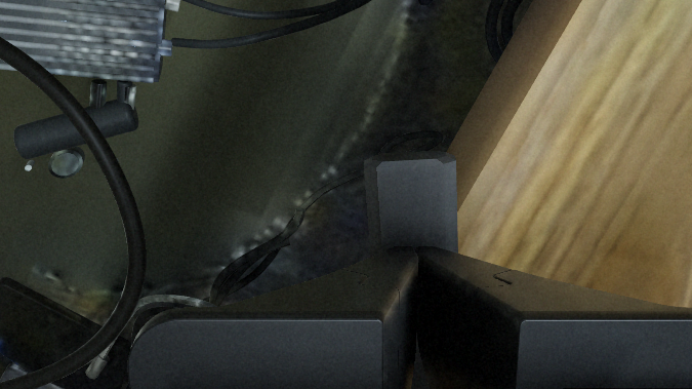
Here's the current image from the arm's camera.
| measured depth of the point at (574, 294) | 118 millimetres |
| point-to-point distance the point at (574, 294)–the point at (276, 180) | 1028 millimetres |
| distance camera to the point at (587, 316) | 104 millimetres |
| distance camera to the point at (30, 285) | 1158 millimetres |
